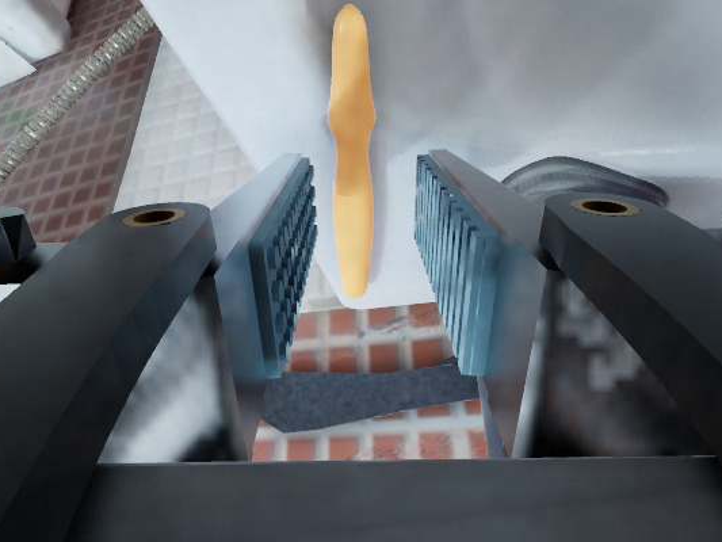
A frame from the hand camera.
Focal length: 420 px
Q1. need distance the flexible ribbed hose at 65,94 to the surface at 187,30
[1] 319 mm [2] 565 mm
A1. [1] 319 mm

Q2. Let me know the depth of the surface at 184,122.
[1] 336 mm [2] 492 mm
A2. [1] 336 mm

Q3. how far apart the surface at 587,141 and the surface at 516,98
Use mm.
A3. 24 mm

